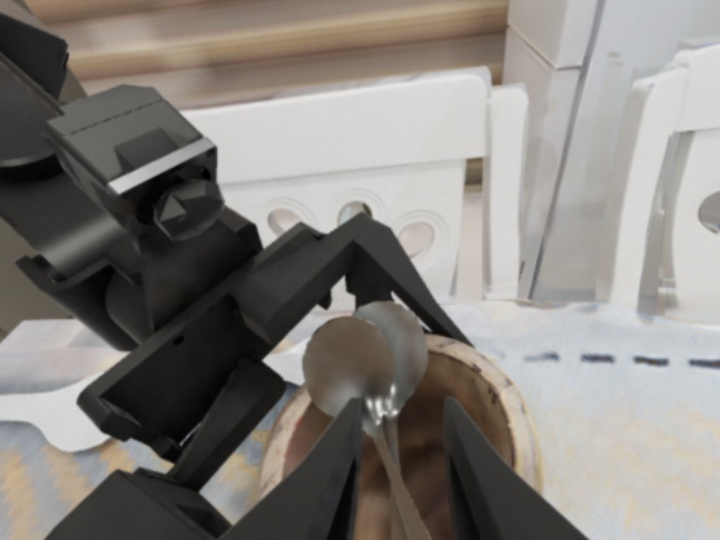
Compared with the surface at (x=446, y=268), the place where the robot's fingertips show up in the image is lower.
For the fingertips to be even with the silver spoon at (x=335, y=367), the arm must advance 30 mm.
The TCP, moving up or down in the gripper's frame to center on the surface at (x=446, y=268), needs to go 56 mm down.
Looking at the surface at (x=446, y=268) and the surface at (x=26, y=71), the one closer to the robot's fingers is the surface at (x=446, y=268).
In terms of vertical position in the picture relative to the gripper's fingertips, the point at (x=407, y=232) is further up.
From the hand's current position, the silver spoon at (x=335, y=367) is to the left.
